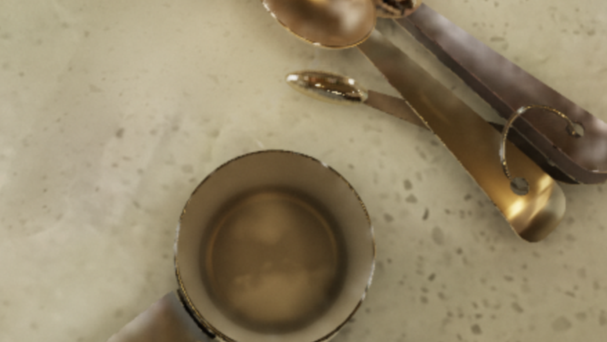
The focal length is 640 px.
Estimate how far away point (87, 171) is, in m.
0.220
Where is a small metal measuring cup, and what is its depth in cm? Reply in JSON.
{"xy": [239, 270], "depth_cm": 19.9}
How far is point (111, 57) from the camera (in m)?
0.238
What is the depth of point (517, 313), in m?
0.199
